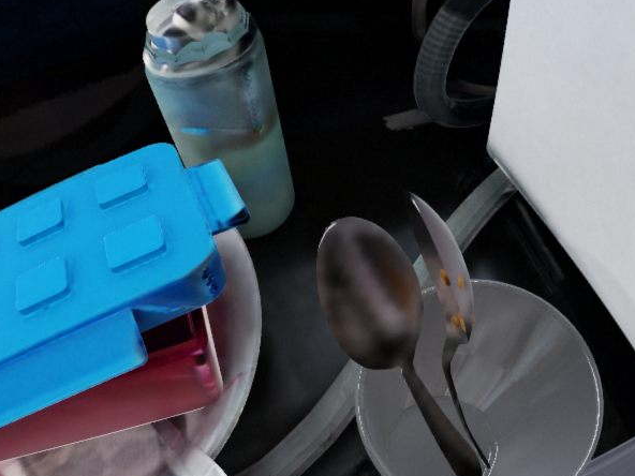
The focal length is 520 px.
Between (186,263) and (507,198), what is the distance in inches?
9.32

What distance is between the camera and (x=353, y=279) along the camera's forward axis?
15.2cm

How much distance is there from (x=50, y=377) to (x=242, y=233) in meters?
0.191

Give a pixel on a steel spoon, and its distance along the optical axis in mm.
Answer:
[453, 269], 142 mm

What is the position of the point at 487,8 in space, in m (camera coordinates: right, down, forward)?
(0.124, -0.176, 0.349)

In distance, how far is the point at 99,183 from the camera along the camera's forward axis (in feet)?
0.780

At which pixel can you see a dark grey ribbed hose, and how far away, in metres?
[453,20], 0.286 metres

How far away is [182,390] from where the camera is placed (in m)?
0.218

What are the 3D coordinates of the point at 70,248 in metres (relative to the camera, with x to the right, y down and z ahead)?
(-0.110, 0.002, 0.212)

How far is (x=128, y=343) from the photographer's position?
0.182 metres

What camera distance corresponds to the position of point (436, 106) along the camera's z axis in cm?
32.3

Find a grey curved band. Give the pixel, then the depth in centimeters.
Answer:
[331,408], 26.6 centimeters

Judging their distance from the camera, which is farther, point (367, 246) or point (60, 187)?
point (60, 187)

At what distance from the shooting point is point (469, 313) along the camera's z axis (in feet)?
0.498

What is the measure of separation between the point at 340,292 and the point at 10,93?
25.8cm

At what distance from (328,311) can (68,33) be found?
0.235m

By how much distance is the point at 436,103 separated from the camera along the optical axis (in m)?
0.321

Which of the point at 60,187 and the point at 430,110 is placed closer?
the point at 60,187

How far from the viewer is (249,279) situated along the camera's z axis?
0.263 metres

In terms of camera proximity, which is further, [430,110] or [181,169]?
[430,110]
